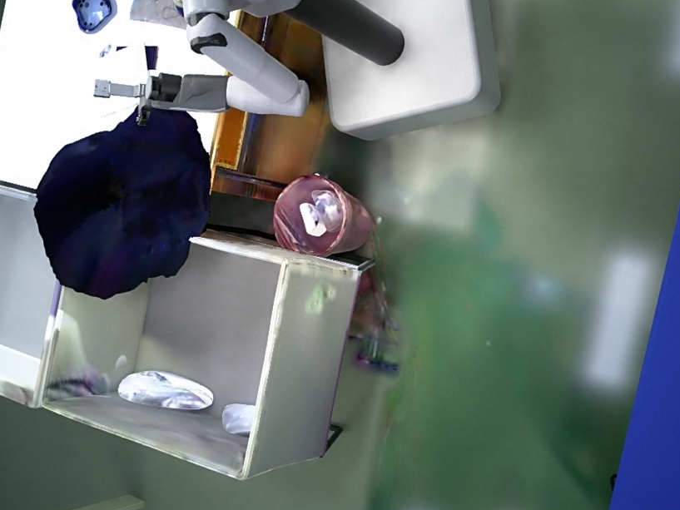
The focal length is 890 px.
camera depth of the dark navy cloth seen at column 117, row 215:
2.6 m
the dark blue tray seen at column 91, row 15 distance from viewpoint:
2.8 m
distance between the dark navy cloth seen at column 117, row 215 and the spot at column 263, row 304:
0.5 m
